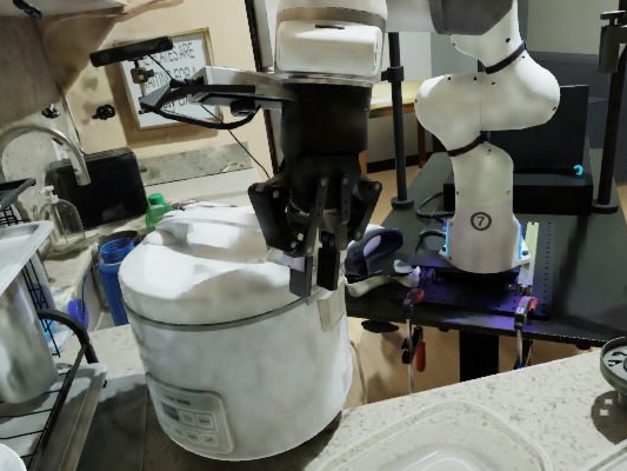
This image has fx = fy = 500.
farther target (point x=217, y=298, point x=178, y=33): point x=178, y=33
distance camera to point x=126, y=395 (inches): 29
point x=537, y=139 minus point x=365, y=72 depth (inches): 41
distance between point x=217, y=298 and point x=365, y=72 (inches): 10
